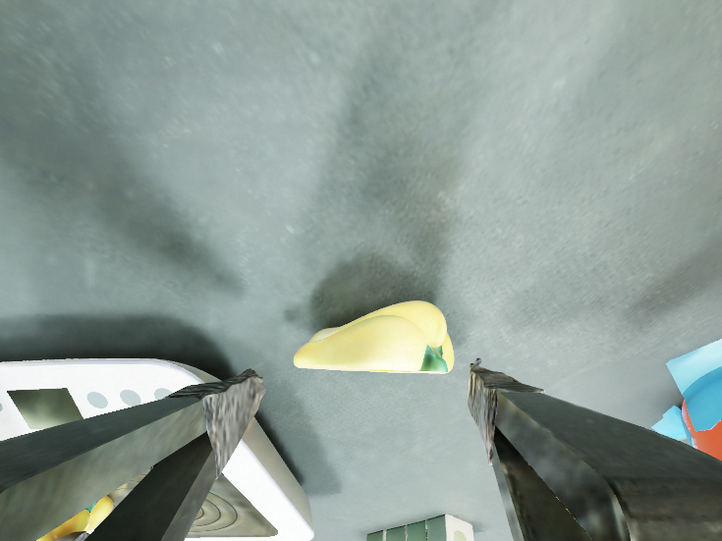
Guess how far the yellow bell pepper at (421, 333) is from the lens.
4.4 inches
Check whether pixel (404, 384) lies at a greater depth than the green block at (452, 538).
no
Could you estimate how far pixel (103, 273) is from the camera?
5.9 inches
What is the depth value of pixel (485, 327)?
5.6 inches
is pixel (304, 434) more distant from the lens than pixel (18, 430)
yes
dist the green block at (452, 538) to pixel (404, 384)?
7.4 inches
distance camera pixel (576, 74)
3.5 inches
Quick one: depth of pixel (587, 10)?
3.2 inches
